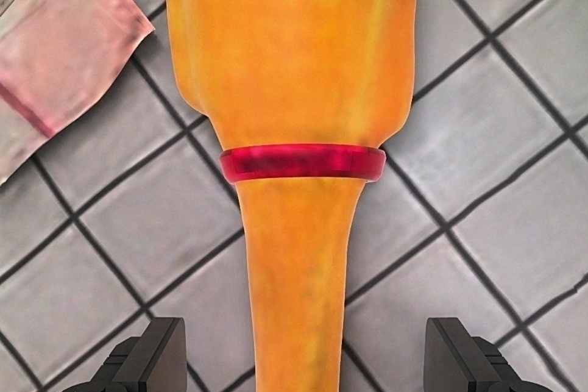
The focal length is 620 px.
From the TCP, which is closer: the spot at <361, 106> or the spot at <308, 292>?
[A] the spot at <308, 292>
[B] the spot at <361, 106>
Answer: [A]
sideways offset the spot at <367, 102> vs gripper
Report lengths in cm.
Answer: 1.6 centimeters right.
Please estimate how far the spot at <367, 102> lies ahead of the gripper tips along its pointing axis. Report lengths in cm.
Answer: 2.0 centimeters.
